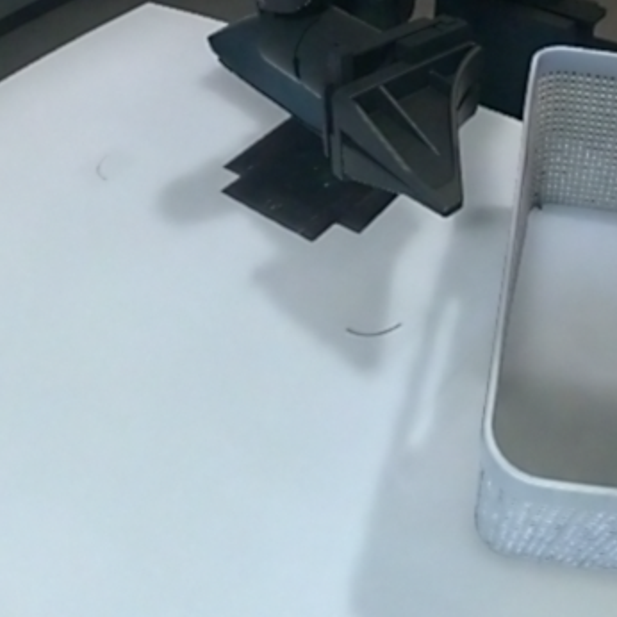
**Question:** Which lies at a shorter distance from the camera: pixel [86, 154] or pixel [542, 312]?
**Answer:** Pixel [542, 312].

**Question:** depth of pixel [296, 175]
**Answer:** 46.3 cm.

**Question:** Tell me whether pixel [302, 245] is closer to the camera than pixel [214, 393].
**Answer:** No.

